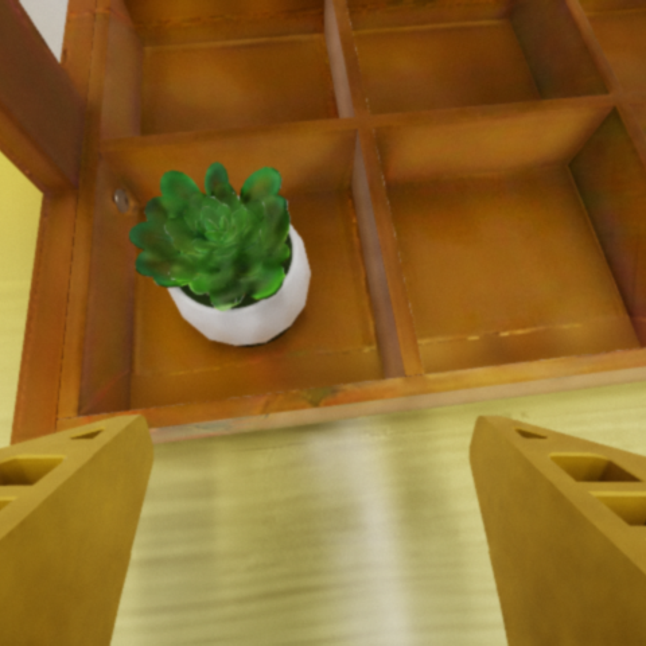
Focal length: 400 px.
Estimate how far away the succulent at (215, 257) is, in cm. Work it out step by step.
Physical size ≈ 5.9 cm
Edge pixels: (144, 275), (300, 237)
Size in the image = √((300 - 144)² + (275 - 237)²) = 161 px
Distance from the camera = focal length × physical size / size in the image = 400 × 5.9 / 161 = 14.7 cm
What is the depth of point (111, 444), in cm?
7.7
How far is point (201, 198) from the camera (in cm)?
14.8
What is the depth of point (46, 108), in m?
0.16
